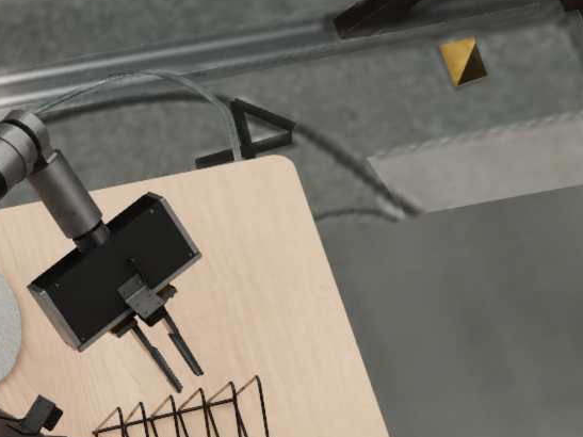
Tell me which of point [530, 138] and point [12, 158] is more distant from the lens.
point [530, 138]
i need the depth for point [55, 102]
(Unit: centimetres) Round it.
405
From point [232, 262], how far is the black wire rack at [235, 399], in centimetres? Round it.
34
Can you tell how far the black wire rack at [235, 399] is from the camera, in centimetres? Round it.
284
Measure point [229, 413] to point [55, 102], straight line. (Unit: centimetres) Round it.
112
